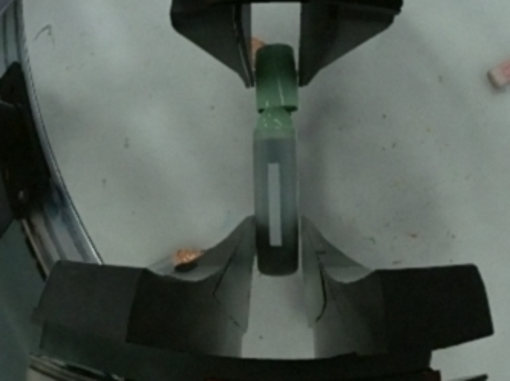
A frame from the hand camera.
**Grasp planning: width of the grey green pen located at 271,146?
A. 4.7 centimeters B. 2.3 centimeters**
B

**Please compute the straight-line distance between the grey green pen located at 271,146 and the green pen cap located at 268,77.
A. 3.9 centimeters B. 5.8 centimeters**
A

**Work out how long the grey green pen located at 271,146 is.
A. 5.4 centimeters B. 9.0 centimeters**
B

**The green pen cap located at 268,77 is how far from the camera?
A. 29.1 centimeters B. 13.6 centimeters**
B

